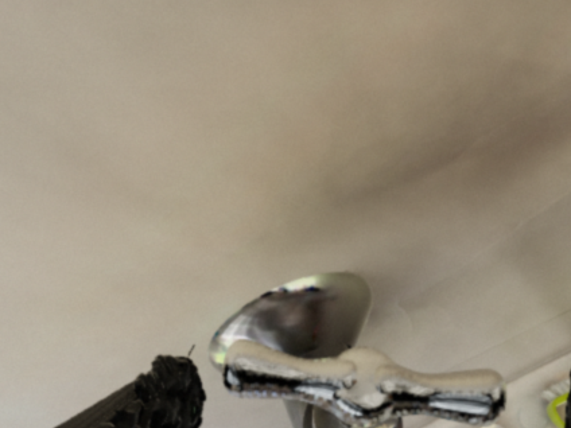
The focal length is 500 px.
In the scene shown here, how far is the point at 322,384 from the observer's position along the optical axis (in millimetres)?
93

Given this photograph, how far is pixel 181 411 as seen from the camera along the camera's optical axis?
0.094 metres

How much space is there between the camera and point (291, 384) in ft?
0.310

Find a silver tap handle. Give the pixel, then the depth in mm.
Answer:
(361, 393), 91 mm

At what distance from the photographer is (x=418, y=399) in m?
0.091

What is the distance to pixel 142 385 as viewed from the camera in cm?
8.0

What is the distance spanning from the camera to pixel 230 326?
0.139m

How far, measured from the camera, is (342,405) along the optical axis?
0.298 ft

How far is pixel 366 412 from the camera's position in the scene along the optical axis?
0.089m

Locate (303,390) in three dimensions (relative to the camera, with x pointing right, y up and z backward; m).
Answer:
(0.004, -0.036, -0.095)
